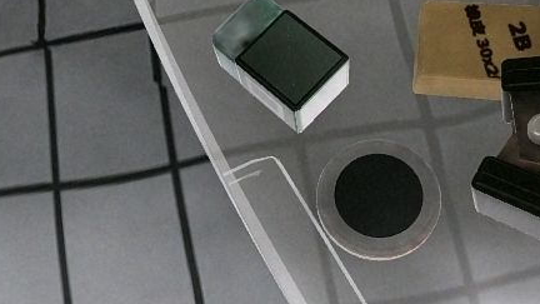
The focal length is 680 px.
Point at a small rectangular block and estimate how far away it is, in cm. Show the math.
Position in the image: (261, 53)
Edge pixels: (231, 16), (331, 101)
Span in the image = sqrt((331 - 231)^2 + (101 - 16)^2) = 131 px
True span ≈ 3.4 cm
Depth = focal length * true span / span in the image = 680 * 3.4 / 131 = 17.6 cm
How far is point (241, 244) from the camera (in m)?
0.19
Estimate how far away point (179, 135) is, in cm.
20.4
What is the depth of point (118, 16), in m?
0.22
